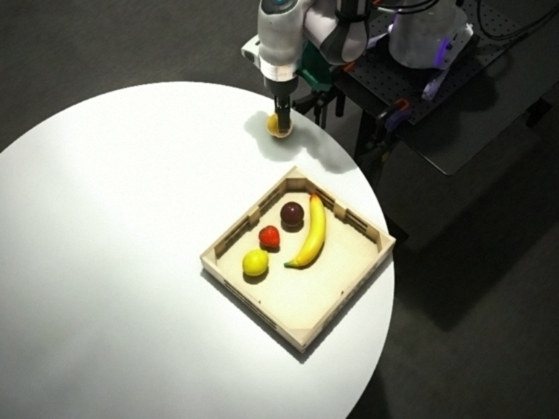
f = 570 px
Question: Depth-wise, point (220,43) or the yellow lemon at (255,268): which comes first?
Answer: The yellow lemon at (255,268)

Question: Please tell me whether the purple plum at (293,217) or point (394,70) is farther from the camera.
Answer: Point (394,70)

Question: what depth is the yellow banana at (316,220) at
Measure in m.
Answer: Approximately 1.23 m

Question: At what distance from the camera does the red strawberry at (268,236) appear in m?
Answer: Approximately 1.21 m

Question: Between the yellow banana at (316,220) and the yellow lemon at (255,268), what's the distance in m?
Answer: Approximately 0.17 m

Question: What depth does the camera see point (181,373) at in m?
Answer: Approximately 1.12 m

